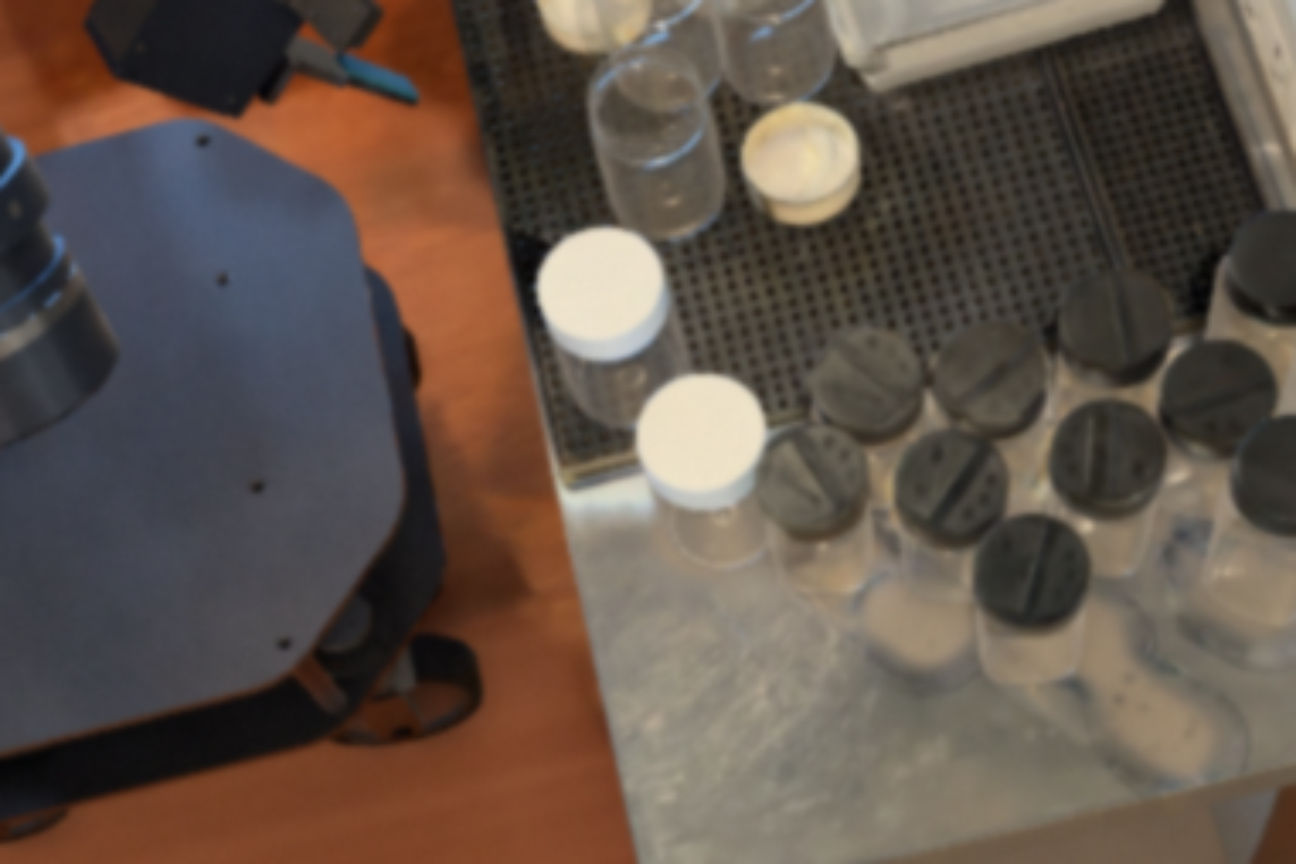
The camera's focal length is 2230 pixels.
Query: 0.044 m wide hole, the clear jar at <648, 151> pass or not
Reply YES or NO.
Result: NO.
Query: What is the true length of the clear jar at <648, 151>, not its size in pixels?
Result: 0.102 m.
